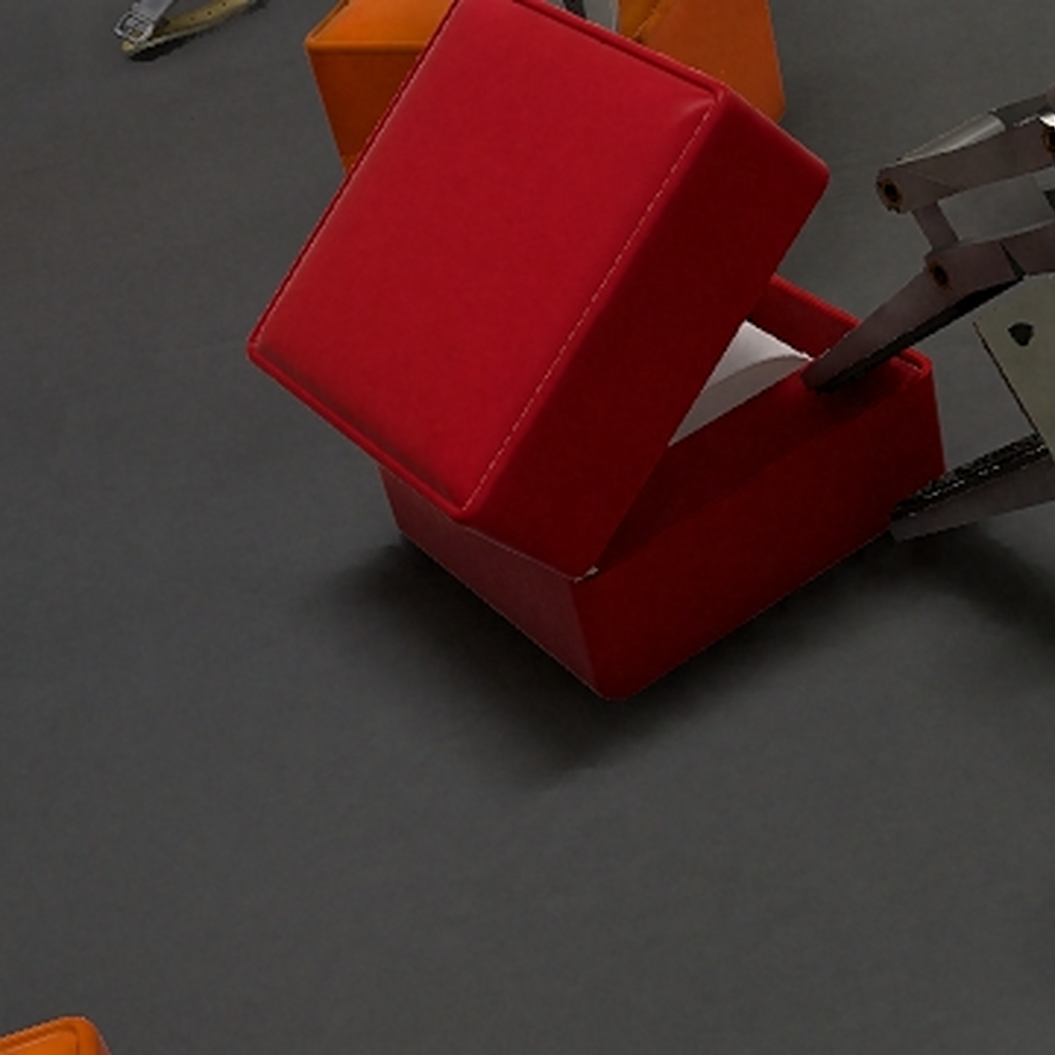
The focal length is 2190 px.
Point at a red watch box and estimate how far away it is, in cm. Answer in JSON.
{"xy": [540, 153], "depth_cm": 45.0}
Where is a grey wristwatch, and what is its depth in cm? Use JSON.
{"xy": [142, 33], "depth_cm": 79.6}
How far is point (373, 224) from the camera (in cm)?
47.7
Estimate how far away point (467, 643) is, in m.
0.509
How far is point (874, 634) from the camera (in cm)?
48.9
